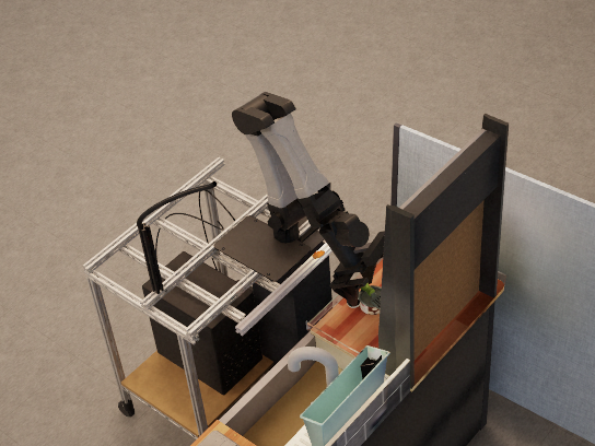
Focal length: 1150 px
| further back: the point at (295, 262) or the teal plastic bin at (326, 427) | point at (295, 262) |
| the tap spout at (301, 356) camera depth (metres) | 2.31 |
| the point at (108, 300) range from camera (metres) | 3.49 |
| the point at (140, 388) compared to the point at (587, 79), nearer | point at (140, 388) |
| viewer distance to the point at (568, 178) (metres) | 3.73 |
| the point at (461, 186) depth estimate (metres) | 2.30 |
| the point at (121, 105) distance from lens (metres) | 4.18 |
